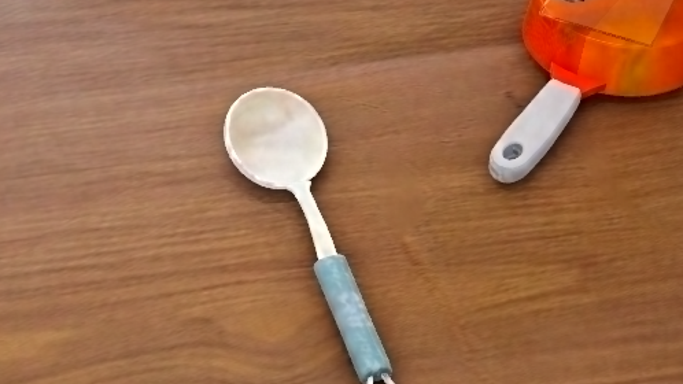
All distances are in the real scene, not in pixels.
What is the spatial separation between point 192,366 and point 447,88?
0.203 m

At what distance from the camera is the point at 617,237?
60.8 cm

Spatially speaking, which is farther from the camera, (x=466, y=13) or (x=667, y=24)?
(x=466, y=13)

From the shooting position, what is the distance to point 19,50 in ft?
2.268

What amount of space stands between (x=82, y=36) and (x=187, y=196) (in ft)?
0.424

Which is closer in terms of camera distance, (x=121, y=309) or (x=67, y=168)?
(x=121, y=309)

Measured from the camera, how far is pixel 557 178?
633 mm

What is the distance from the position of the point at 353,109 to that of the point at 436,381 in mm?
163

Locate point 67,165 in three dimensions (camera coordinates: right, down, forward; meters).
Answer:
(-0.125, -0.012, 0.633)

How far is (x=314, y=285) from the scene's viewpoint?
58.5 cm

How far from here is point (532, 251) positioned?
601mm

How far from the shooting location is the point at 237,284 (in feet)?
1.918

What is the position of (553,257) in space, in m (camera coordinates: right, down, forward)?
(0.090, 0.028, 0.599)

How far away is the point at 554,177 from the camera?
633 millimetres

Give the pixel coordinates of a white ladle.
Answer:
[270,144]

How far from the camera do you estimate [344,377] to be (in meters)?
0.552

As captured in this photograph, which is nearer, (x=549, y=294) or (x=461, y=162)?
(x=549, y=294)
